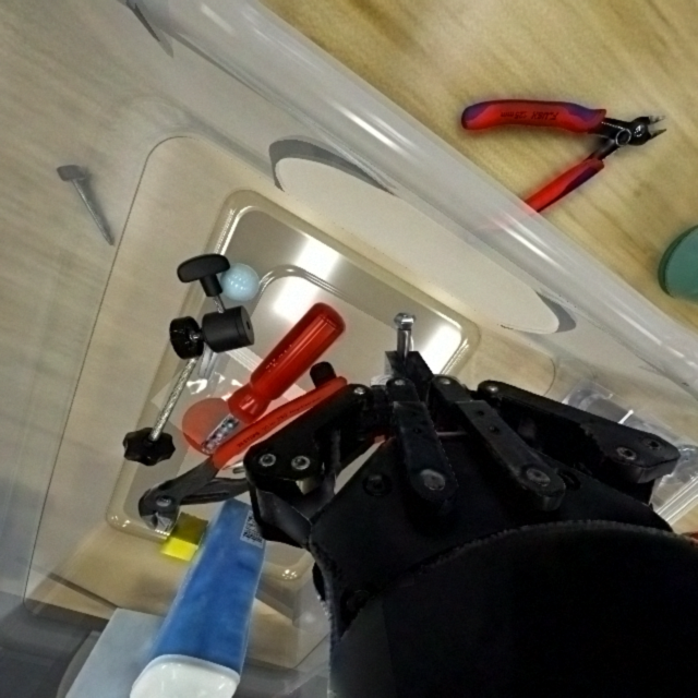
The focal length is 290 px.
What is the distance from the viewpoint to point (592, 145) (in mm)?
189

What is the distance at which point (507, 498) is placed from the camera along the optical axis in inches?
2.90

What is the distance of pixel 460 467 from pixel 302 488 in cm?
4.5

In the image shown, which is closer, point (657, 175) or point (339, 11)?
point (339, 11)

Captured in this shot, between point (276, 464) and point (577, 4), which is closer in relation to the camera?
point (276, 464)

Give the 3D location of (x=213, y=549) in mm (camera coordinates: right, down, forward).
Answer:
(-110, 162, 237)

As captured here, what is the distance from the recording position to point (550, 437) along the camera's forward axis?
10.5 centimetres

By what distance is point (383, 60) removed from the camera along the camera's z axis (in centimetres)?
16.9

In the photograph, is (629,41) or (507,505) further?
(629,41)

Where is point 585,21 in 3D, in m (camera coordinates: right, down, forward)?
(0.134, -0.185, 0.166)

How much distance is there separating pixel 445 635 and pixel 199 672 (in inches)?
9.42

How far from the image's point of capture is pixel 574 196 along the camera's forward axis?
7.87 inches

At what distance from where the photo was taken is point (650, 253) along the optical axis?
0.216 m

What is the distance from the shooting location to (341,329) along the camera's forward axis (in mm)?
200

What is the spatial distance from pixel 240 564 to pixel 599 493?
262 millimetres

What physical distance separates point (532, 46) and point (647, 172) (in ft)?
0.368

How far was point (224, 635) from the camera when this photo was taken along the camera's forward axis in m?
0.196
